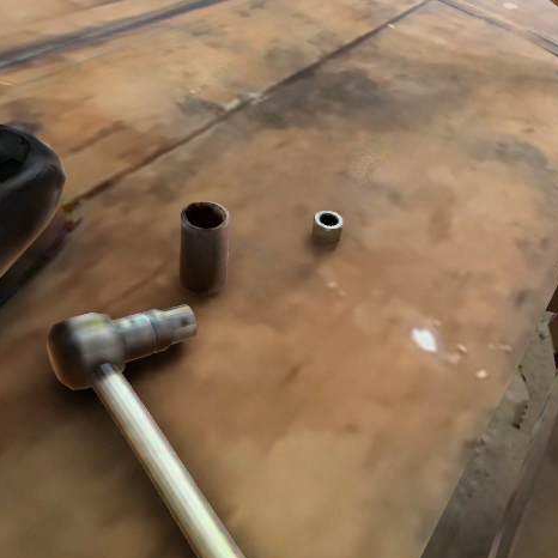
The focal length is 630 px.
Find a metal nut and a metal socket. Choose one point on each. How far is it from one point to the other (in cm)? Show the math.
Metal nut: pixel (328, 236), depth ≈ 32.1 cm
Metal socket: pixel (206, 246), depth ≈ 26.6 cm
Offset in the image plane ≈ 5.3 cm
Depth offset = 32.1 - 26.6 = 5.5 cm
Distance = sqrt(offset in the image plane^2 + depth offset^2) = sqrt(5.3^2 + 5.5^2) = 7.6 cm
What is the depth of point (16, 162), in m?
0.269
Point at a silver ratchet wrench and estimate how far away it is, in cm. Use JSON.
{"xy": [80, 338], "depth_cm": 22.4}
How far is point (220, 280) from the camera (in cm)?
28.6
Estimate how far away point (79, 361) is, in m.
0.223
